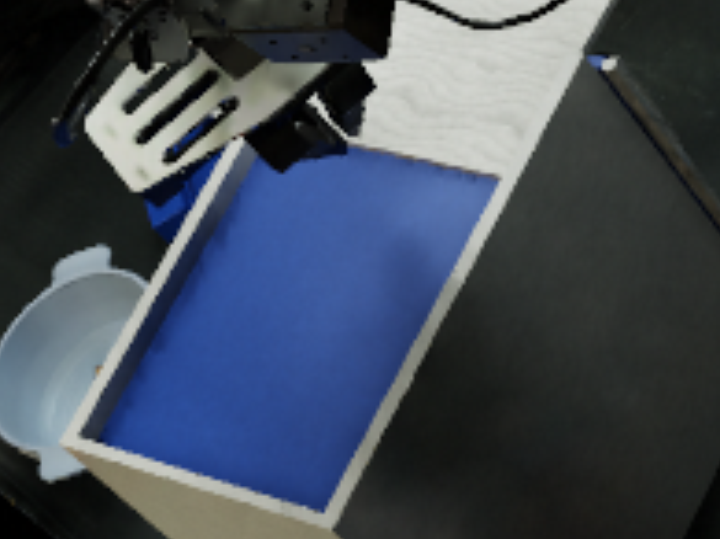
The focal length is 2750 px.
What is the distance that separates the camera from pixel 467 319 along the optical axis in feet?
3.840

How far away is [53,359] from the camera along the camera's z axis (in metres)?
1.612

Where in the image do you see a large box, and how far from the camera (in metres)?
(430,518), 1.175 metres

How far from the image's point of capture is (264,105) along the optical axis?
1.098 meters

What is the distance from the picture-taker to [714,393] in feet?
4.342

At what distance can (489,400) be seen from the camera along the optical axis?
1.192 m

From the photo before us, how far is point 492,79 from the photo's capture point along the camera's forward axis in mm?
1230

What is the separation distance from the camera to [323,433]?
1.174m
